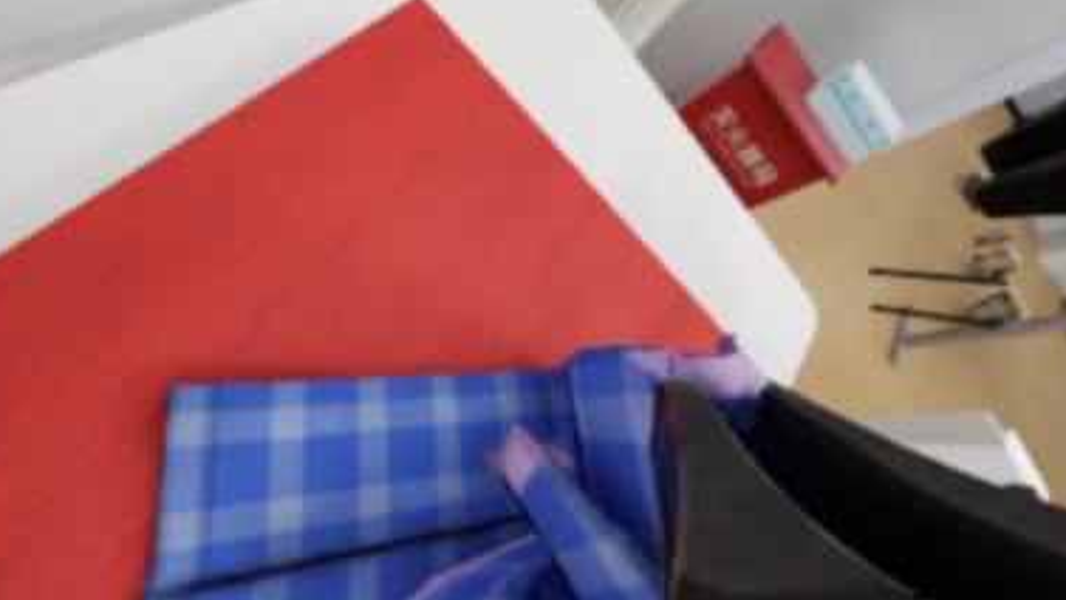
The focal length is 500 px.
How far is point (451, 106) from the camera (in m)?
0.34
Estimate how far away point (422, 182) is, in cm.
31.1
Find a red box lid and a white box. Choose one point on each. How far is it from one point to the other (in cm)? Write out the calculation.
Red box lid: pixel (779, 69), depth ~ 109.4 cm
White box: pixel (855, 89), depth ~ 104.4 cm
Gap in the image plane ~ 14.6 cm
Depth gap = 109.4 - 104.4 = 5.0 cm
Distance = sqrt(gap in the image plane**2 + depth gap**2) = sqrt(14.6**2 + 5.0**2) = 15.4 cm
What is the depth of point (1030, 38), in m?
1.02
